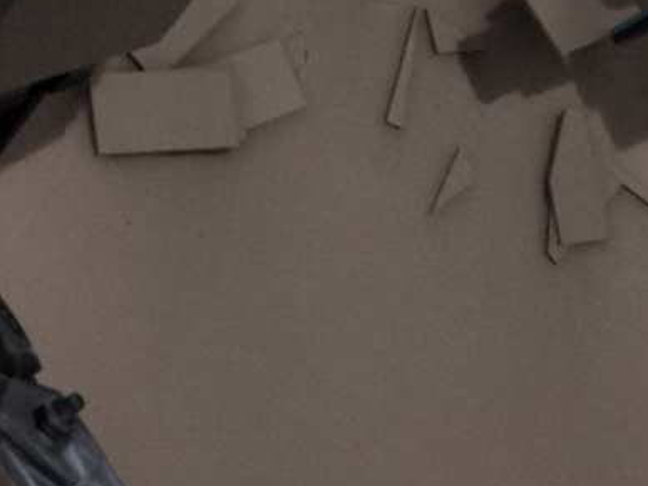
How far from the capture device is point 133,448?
0.567 metres

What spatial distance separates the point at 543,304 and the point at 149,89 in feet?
0.815

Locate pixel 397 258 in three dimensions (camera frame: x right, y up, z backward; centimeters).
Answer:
(3.6, -0.8, -67.5)

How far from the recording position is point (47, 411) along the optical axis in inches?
16.86

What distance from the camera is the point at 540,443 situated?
70.0cm

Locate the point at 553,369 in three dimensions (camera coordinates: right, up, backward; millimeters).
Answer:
(118, -65, -716)

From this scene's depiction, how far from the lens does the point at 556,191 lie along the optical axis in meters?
0.738

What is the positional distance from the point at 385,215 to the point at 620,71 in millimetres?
203

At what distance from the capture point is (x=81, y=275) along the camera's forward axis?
0.571m

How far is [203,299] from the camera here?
0.605 metres

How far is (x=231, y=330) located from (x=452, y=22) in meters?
0.229

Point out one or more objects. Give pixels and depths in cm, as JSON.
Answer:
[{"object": "blue handled metal shears", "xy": [25, 438], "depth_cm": 42.3}]

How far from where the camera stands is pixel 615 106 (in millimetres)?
789

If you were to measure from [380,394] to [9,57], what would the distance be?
330mm

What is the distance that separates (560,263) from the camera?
73.7 centimetres
